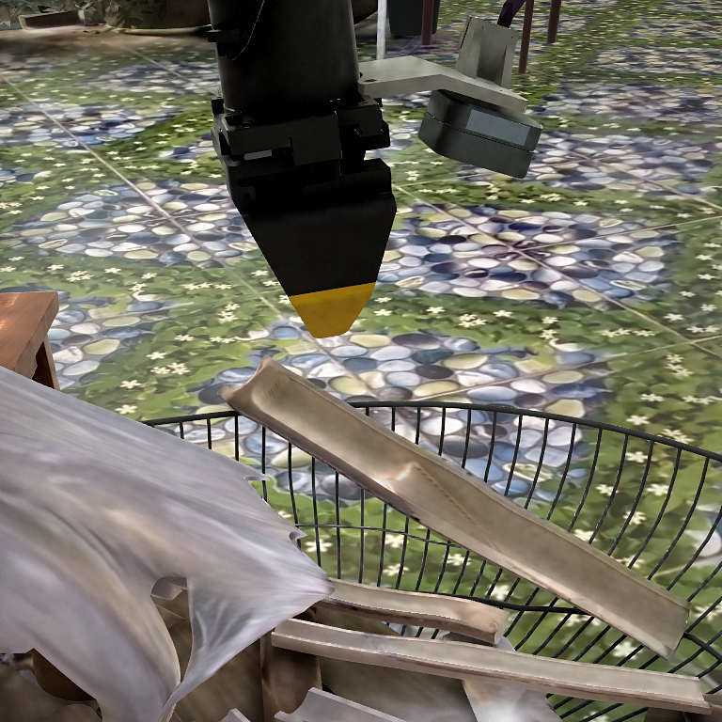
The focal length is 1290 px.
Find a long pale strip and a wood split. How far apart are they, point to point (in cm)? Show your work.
Long pale strip: pixel (539, 670), depth ≈ 49.5 cm
Wood split: pixel (580, 583), depth ≈ 55.0 cm
Gap in the image plane ≈ 3.5 cm
Depth gap = 55.0 - 49.5 = 5.5 cm
Straight-line distance = √(gap in the image plane² + depth gap²) = √(3.5² + 5.5²) = 6.5 cm
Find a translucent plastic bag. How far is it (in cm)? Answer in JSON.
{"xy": [188, 508], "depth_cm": 45.8}
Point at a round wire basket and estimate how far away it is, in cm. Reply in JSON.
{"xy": [572, 420], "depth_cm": 60.8}
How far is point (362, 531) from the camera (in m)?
0.610
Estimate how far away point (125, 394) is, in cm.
144.3
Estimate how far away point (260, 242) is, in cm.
50.0
